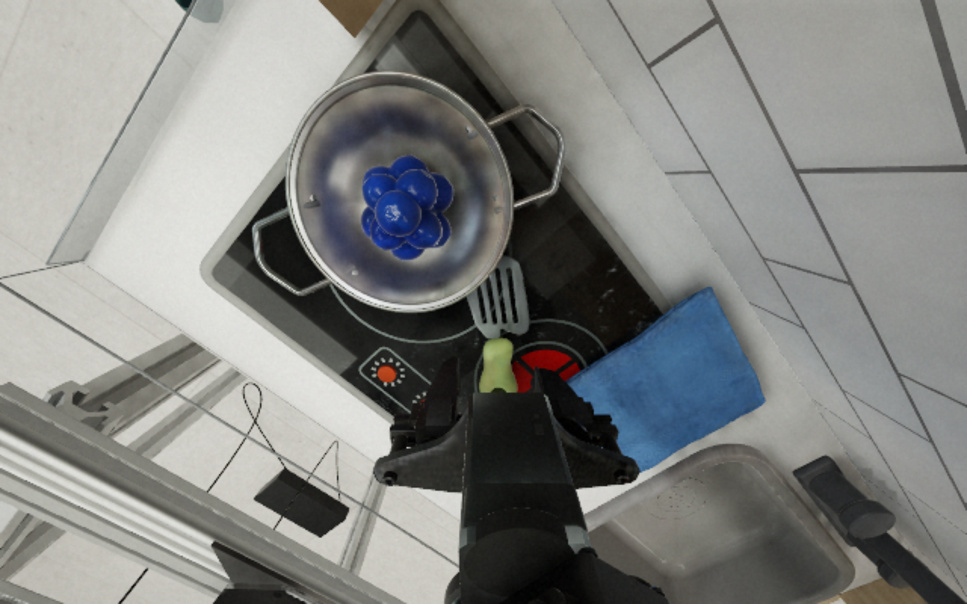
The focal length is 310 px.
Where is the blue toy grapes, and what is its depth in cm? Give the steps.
Pixel: (410, 231)
Edges: (404, 260), (409, 155)
Apparent span = sqrt((409 - 404)**2 + (260 - 155)**2) = 105 px
True span ~ 4.8 cm
Depth = focal length * true span / apparent span = 310 * 4.8 / 105 = 14.2 cm
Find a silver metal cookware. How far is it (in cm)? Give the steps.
Pixel: (357, 120)
Edges: (285, 165), (512, 225)
Apparent span = sqrt((512 - 285)**2 + (225 - 165)**2) = 235 px
True span ~ 9.8 cm
Depth = focal length * true span / apparent span = 310 * 9.8 / 235 = 12.9 cm
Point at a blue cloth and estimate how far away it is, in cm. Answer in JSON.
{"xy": [692, 376], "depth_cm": 19.3}
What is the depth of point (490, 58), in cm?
14.2
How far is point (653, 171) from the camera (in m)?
0.160
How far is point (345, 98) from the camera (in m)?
0.122
